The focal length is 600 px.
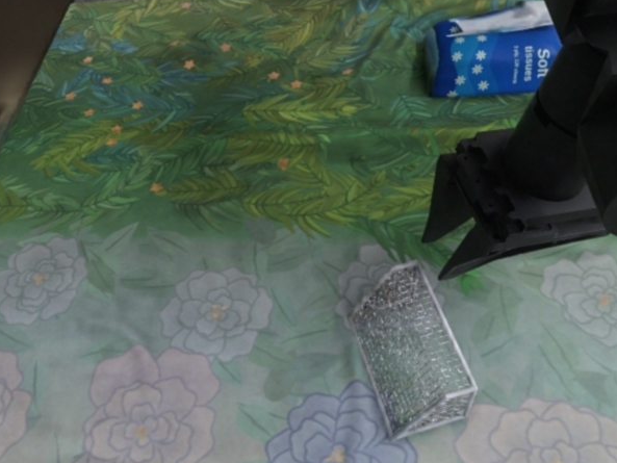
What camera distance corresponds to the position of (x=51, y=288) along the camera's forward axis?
0.57m

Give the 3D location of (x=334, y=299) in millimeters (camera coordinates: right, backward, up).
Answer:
(23, -531, -60)

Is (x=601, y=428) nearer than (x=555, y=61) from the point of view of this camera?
No

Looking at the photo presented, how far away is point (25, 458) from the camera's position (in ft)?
1.57

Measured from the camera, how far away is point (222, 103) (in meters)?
0.69

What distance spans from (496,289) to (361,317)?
4.74 inches

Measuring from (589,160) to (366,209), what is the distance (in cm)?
30.0

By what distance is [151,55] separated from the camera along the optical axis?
746 mm

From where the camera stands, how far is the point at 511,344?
1.615 ft

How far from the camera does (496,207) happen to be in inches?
14.98

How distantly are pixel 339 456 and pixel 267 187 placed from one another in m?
0.27

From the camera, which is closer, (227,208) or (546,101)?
(546,101)

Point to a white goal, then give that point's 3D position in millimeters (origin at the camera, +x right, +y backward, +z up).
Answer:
[401,434], at (69, -448, -152)

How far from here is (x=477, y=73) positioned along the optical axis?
2.087 feet

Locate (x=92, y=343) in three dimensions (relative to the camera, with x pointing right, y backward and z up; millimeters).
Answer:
(-191, -530, -99)

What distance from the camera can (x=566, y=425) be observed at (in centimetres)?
45.2

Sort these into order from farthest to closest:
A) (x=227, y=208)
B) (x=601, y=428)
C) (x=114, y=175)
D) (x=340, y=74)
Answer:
(x=340, y=74) > (x=114, y=175) > (x=227, y=208) > (x=601, y=428)

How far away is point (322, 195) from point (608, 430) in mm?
318
